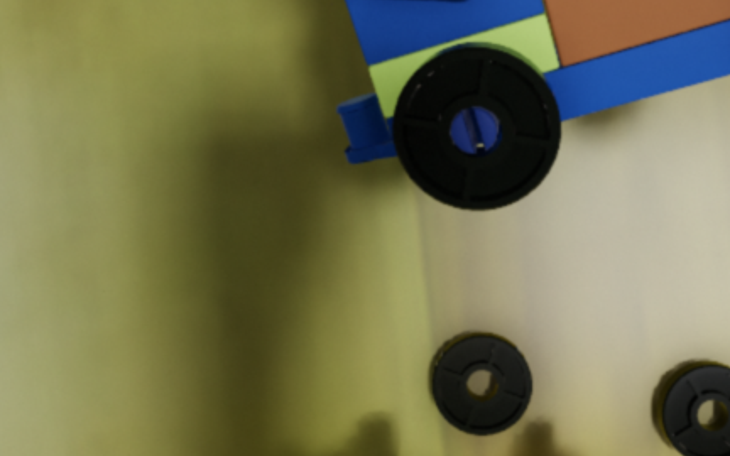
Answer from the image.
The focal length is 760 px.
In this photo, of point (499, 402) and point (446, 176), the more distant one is point (499, 402).
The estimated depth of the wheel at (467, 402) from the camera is 8 inches.
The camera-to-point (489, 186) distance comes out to 5 inches.
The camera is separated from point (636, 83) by 5 inches.
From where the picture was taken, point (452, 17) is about 5 inches away.
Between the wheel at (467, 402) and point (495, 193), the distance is 4 inches.
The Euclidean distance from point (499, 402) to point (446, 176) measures 4 inches.
